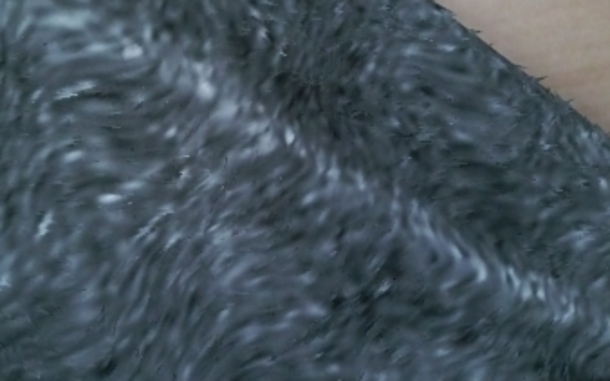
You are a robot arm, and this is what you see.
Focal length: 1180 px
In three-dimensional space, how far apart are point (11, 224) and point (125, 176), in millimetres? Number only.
13
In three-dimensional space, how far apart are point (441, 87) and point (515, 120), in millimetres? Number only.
10
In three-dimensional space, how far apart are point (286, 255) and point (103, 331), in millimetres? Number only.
22
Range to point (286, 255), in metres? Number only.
0.133
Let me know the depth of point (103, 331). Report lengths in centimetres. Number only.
12.5
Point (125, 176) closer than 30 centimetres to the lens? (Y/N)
Y
